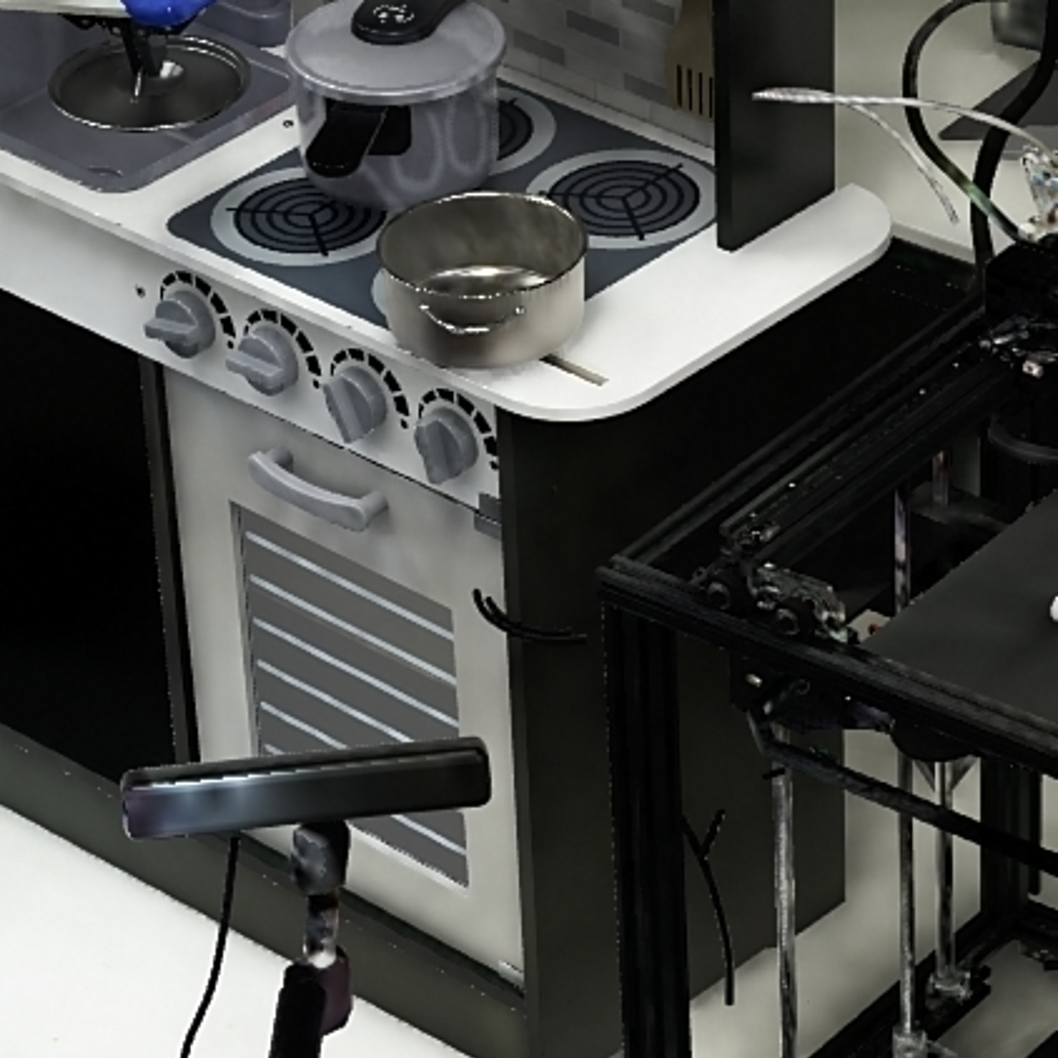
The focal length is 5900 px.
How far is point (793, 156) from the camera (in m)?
3.429
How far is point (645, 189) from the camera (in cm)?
349.0
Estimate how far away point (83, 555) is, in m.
4.023
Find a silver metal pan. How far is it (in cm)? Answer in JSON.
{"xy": [500, 297], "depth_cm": 329.6}
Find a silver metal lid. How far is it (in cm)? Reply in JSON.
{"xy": [81, 89], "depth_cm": 344.1}
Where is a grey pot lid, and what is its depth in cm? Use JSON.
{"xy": [329, 61], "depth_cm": 345.2}
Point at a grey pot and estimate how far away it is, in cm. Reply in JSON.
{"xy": [359, 141], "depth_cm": 339.9}
